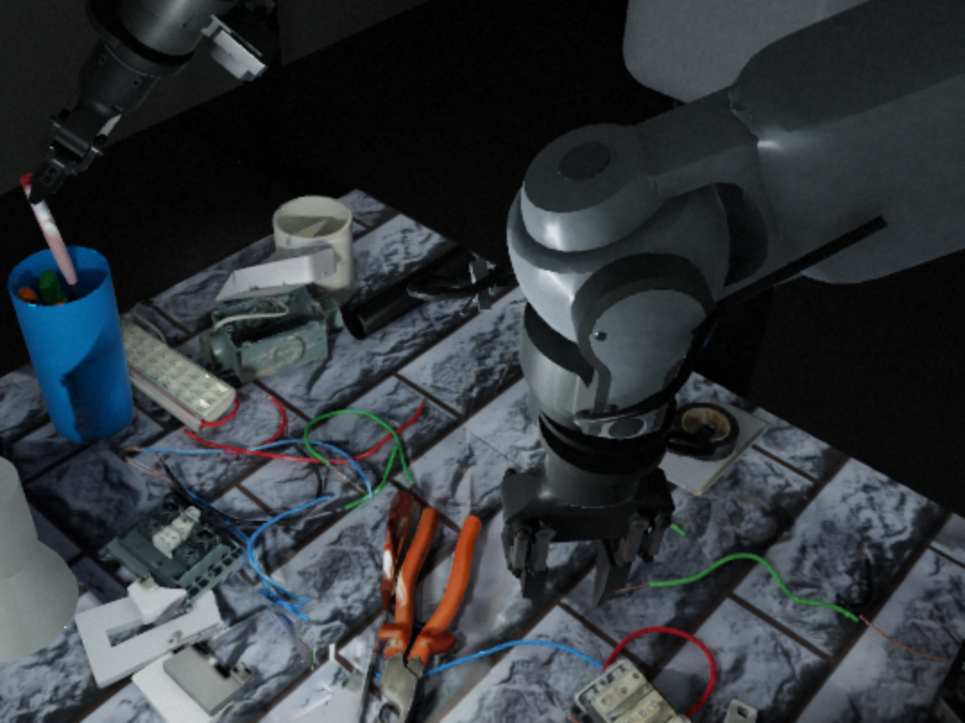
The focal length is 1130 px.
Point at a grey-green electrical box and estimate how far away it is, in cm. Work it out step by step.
Location: (281, 342)
Edges: (202, 354), (340, 310)
Size in the image = √((340 − 202)² + (354 − 310)²) = 145 px
Physical size ≈ 14.0 cm
Depth = focal length × physical size ÷ size in the image = 1130 × 14.0 ÷ 145 = 109.1 cm
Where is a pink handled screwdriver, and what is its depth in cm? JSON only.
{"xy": [68, 272], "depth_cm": 94.4}
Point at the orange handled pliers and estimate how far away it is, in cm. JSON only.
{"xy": [430, 637], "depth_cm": 84.2}
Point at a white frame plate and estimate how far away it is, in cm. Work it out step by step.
Location: (145, 603)
Edges: (84, 649), (209, 590)
Size in the image = √((209 − 84)² + (649 − 590)²) = 138 px
Physical size ≈ 10.1 cm
Depth = focal length × physical size ÷ size in the image = 1130 × 10.1 ÷ 138 = 82.7 cm
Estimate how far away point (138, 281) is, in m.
2.418
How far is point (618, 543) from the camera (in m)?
0.651
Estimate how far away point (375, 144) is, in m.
2.847
